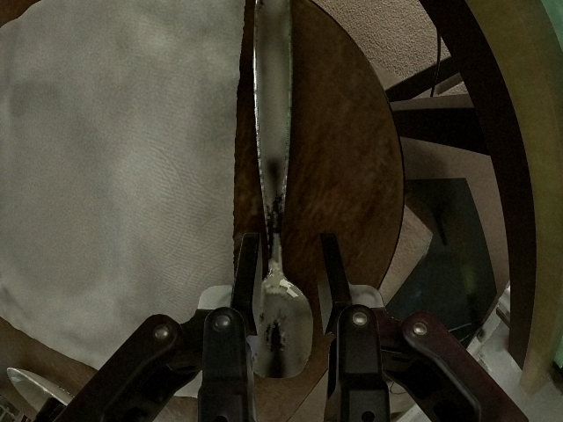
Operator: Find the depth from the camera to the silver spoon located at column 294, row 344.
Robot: 5.3 inches.
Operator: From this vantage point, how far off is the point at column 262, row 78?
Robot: 3.7 inches.
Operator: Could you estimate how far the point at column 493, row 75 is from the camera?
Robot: 4.1 inches.
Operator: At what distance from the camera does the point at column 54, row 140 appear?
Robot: 4.2 inches.
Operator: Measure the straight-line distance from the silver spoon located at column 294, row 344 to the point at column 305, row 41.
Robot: 6.1 inches.
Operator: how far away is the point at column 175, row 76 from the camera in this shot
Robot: 3.8 inches.
